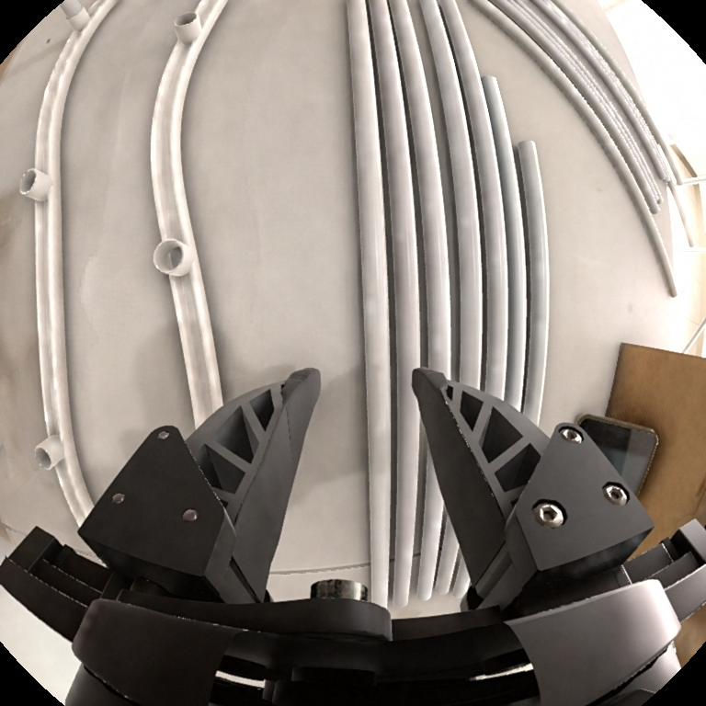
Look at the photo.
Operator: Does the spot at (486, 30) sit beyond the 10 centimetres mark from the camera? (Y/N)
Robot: Y
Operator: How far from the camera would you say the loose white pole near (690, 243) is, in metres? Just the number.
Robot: 0.237
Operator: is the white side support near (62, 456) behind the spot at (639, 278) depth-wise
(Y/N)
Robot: N
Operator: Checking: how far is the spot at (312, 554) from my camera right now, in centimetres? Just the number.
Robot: 17.6
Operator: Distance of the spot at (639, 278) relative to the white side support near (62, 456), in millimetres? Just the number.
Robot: 475
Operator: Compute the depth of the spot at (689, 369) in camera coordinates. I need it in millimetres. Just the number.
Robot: 141
